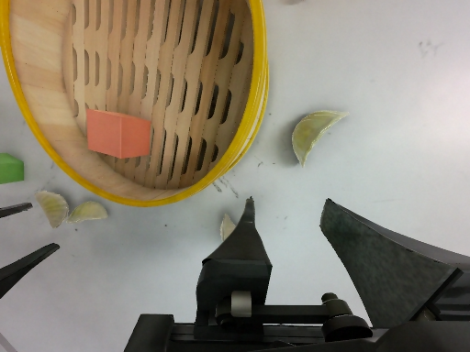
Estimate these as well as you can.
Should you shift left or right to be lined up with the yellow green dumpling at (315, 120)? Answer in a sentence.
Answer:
In the photo, the yellow green dumpling at (315, 120) is found to the right of the gripper.
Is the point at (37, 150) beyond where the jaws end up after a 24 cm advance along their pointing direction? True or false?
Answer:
False.
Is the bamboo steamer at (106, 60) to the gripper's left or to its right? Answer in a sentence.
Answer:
With respect to the fingers, the bamboo steamer at (106, 60) is located on the left.
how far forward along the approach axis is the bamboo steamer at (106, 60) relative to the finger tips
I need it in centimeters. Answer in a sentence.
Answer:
Measured along the approach axis, the fingertips are short of the bamboo steamer at (106, 60) by 8.2 cm.
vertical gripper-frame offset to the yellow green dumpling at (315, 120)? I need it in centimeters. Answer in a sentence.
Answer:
Viewed through the wrist-mounted camera, the yellow green dumpling at (315, 120) is displaced vertically from the gripper's boresight by 6.3 cm up.
